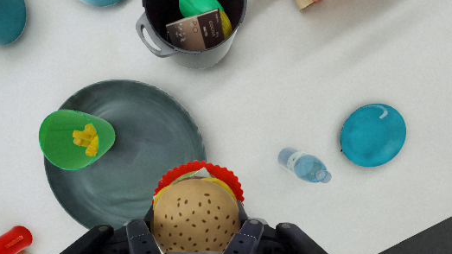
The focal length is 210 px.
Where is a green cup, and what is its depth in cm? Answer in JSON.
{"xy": [55, 135], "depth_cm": 29.3}
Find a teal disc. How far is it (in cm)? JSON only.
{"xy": [379, 126], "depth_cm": 33.3}
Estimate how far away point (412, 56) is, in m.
0.32
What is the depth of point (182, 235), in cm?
14.1
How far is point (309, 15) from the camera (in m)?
0.32
